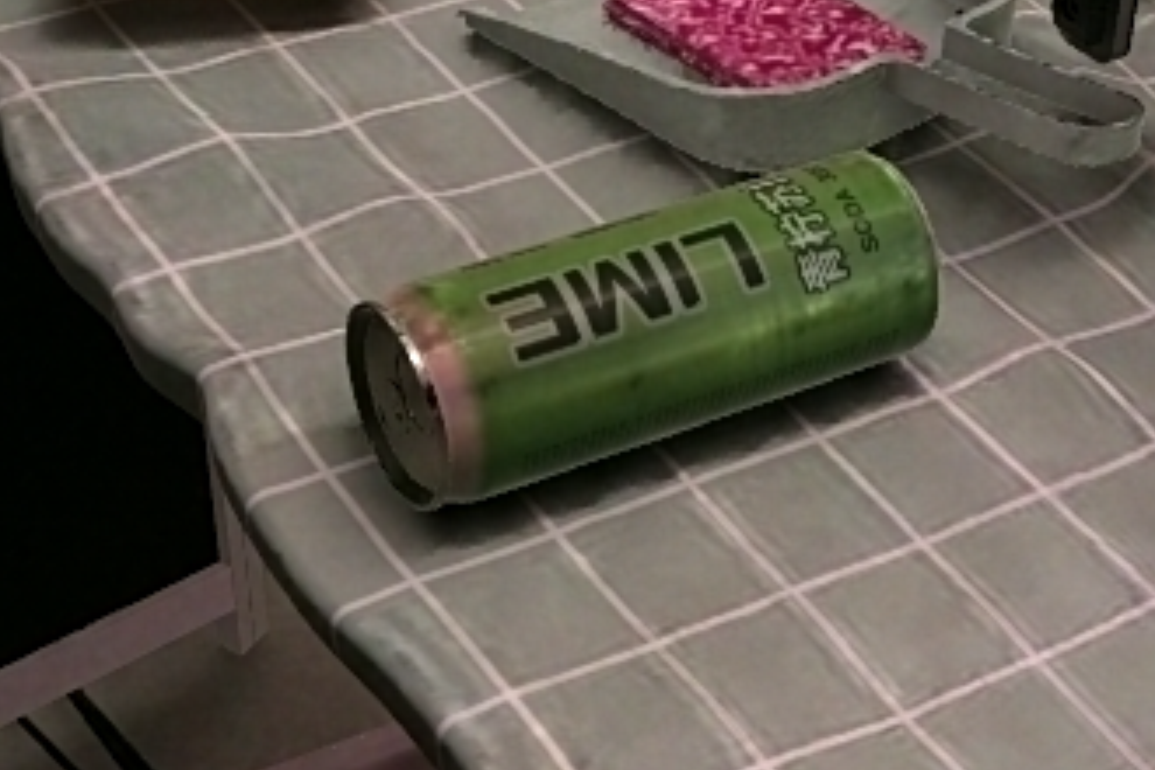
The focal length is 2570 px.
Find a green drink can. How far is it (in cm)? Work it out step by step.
Pixel: (586, 306)
Edge pixels: (361, 414), (937, 244)
Span in the image = sqrt((937 - 361)^2 + (414 - 244)^2) = 601 px
Real span: about 15.1 cm
Depth = focal length * real span / span in the image = 2570 * 15.1 / 601 = 64.6 cm
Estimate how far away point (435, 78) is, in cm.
78.2
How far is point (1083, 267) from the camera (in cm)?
73.3
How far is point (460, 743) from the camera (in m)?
0.57
